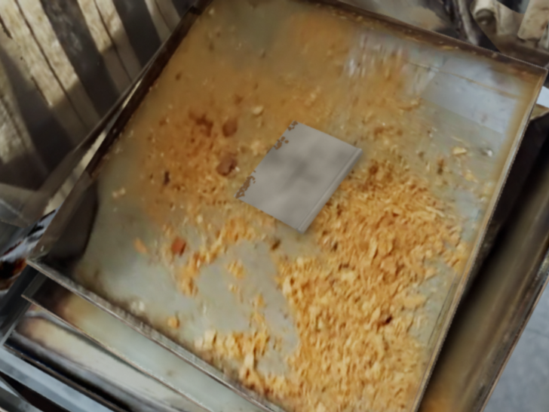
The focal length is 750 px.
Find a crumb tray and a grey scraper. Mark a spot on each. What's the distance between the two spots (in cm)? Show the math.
Crumb tray: pixel (195, 271), depth: about 76.6 cm
Grey scraper: pixel (299, 200), depth: about 77.6 cm
Gap in the image plane: about 13.0 cm
Depth gap = 77.6 - 76.6 = 1.0 cm
Distance = sqrt(gap in the image plane^2 + depth gap^2) = sqrt(13.0^2 + 1.0^2) = 13.0 cm
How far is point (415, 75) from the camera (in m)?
0.831
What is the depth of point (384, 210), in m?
0.758
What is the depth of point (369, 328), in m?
0.701
